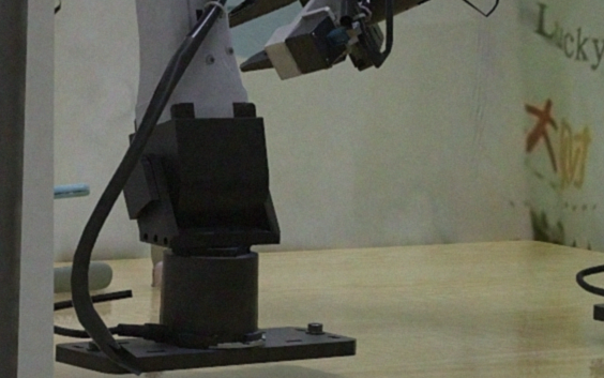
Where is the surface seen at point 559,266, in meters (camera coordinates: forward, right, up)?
(3.127, 0.211, -0.063)

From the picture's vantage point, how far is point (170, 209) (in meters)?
2.418

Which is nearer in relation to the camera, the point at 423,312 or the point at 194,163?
the point at 194,163

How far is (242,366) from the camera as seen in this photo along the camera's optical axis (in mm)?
2524

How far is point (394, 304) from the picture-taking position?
2856 millimetres

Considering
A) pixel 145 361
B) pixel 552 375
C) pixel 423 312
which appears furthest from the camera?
pixel 423 312

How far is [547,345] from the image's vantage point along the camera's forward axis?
2674 mm

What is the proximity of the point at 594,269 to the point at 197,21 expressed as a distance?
430 mm

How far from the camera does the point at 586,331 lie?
275.1cm

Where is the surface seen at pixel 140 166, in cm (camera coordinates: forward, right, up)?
(242.7, -10.3, 1.4)

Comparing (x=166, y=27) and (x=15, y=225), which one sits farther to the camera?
(x=166, y=27)

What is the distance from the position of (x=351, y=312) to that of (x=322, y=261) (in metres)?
0.294

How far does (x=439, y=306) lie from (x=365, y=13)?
0.837 feet

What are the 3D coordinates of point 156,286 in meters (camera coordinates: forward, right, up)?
(2.900, -0.111, -0.074)

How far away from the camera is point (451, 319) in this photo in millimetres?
2786

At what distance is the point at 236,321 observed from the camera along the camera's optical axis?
7.964ft

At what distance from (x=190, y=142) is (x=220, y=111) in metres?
0.034

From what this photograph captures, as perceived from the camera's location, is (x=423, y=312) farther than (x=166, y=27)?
Yes

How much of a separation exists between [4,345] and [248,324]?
1.504ft

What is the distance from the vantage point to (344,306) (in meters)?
2.834

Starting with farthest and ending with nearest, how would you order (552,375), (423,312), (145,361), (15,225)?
1. (423,312)
2. (552,375)
3. (145,361)
4. (15,225)

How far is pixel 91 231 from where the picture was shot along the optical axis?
236.4 cm

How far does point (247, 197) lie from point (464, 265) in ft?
2.256
